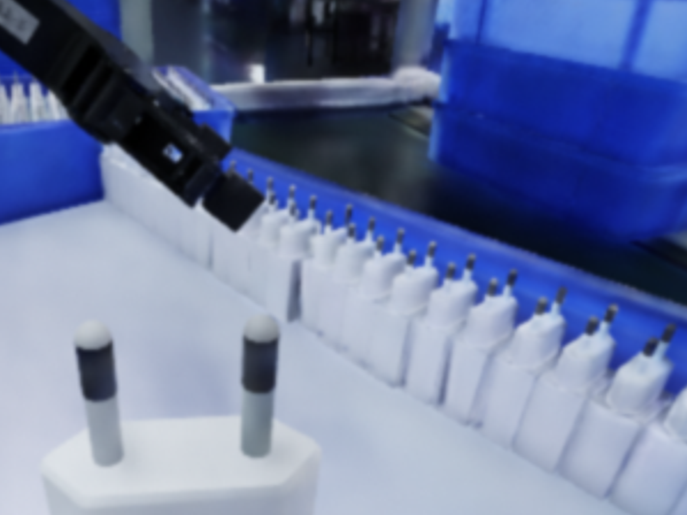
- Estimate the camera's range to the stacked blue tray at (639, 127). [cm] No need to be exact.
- 60 centimetres
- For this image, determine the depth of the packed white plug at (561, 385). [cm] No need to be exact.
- 31 centimetres
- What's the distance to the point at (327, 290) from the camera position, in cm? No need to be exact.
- 39 centimetres
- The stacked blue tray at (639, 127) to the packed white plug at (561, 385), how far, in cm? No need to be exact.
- 36 centimetres
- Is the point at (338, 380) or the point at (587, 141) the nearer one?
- the point at (338, 380)
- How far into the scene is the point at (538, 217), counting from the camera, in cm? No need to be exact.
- 71 centimetres
